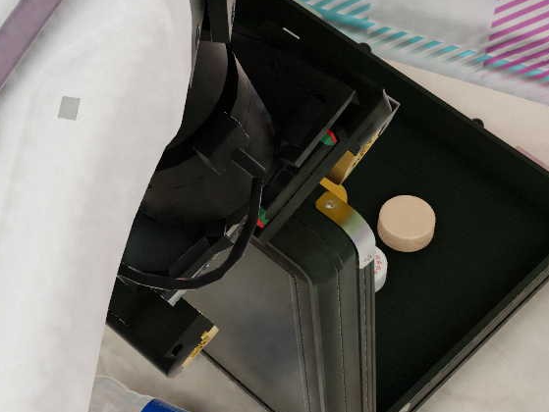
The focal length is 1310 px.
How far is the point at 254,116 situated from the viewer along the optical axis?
425 millimetres

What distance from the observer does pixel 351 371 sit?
1.978 feet

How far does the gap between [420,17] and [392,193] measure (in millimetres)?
160

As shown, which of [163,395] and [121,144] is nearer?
[121,144]

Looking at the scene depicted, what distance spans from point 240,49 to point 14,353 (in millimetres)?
262

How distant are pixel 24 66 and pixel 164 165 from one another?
15.4 centimetres

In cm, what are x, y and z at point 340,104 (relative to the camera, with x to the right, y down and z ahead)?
(2.2, -3.5, 44.8)

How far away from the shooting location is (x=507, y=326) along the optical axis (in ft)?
2.535

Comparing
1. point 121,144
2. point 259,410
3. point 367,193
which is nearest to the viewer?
point 121,144

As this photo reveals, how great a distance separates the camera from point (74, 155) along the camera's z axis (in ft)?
0.800

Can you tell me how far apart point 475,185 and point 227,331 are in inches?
9.89

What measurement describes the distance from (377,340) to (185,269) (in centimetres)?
33.6

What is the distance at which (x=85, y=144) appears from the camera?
0.246m

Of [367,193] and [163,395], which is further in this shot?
[367,193]

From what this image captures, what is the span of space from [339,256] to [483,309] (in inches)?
11.00

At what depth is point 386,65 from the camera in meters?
0.851

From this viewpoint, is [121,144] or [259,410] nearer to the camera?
[121,144]

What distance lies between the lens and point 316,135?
44.5 centimetres

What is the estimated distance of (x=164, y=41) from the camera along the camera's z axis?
0.272 m

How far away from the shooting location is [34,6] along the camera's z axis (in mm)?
247

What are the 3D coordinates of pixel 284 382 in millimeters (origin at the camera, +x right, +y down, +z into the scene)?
(5, 84, 631)

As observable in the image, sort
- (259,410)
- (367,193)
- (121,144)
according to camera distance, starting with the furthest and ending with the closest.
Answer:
(367,193)
(259,410)
(121,144)

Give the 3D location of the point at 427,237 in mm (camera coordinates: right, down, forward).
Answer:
(92, 19, 795)
